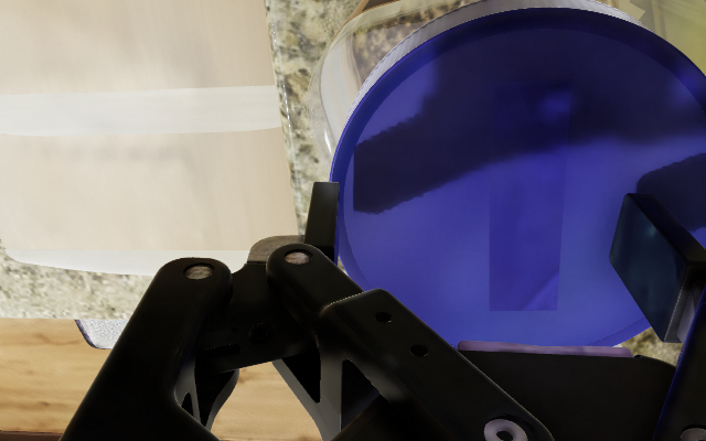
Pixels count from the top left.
Q: How far is point [136, 19] from the end effector fingertips? (in m)
A: approx. 0.342 m
Q: Point [73, 1]: left or right of the hand?
A: left
Q: Left of the end effector or right of it, where's point [273, 157]?
A: left
Q: Suppose you drive the end effector forward by 0.6 m. Would you still come up short of point [73, 1]? Write 1 for yes and 0 for no.
A: 0
